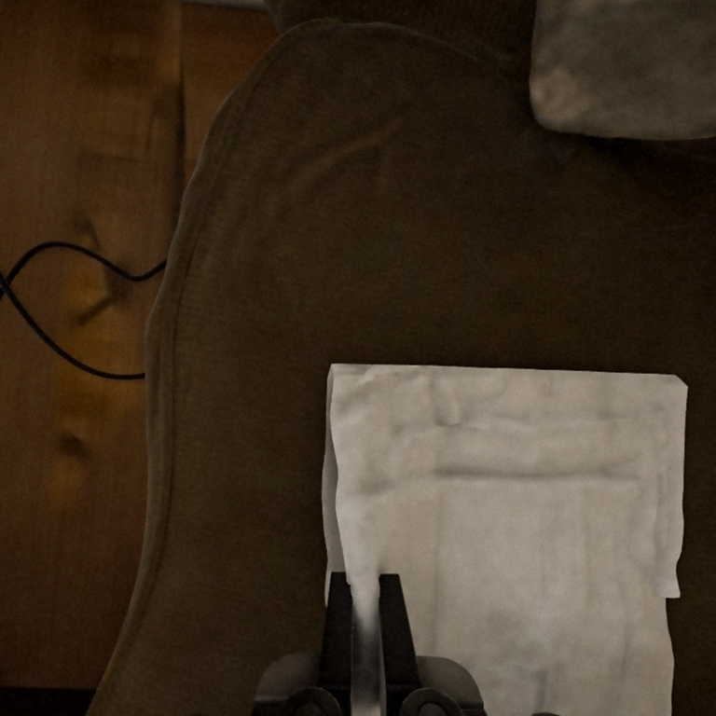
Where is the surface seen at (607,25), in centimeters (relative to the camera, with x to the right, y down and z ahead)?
(10.2, -13.7, 13.5)

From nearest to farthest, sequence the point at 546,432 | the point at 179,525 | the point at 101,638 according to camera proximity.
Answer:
the point at 546,432, the point at 179,525, the point at 101,638

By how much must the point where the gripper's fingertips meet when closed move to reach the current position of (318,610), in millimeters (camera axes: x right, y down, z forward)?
(-21, 44, 57)

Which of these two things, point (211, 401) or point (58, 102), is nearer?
point (211, 401)

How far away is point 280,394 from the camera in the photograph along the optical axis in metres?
0.153

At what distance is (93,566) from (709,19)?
986 millimetres

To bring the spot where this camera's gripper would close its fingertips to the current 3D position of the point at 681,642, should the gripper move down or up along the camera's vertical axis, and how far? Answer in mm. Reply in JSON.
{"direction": "down", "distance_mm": 73}

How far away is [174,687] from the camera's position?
15.8cm

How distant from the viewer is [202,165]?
16.4 centimetres

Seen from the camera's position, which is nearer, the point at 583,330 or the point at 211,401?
the point at 211,401

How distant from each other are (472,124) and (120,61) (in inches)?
33.99

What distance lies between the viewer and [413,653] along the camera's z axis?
72mm

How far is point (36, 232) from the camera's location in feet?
2.165

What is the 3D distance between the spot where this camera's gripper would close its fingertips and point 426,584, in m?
0.035

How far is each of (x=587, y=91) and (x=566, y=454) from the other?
17.8cm

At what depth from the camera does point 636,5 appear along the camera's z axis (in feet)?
0.405

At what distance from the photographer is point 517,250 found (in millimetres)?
174

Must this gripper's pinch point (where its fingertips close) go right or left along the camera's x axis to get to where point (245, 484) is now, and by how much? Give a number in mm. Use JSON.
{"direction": "left", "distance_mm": 55}

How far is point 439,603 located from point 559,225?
193mm

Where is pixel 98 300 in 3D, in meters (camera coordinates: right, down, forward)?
(-0.517, -0.114, 0.656)

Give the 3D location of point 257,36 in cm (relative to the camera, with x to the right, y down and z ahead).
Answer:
(-20.1, -64.4, 66.1)

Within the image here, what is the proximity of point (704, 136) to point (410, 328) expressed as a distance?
16.6cm

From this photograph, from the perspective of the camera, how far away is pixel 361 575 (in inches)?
3.69

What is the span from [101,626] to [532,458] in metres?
0.906

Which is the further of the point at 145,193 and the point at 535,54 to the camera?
the point at 145,193

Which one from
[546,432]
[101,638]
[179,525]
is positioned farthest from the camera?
[101,638]

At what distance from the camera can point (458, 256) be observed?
6.63 inches
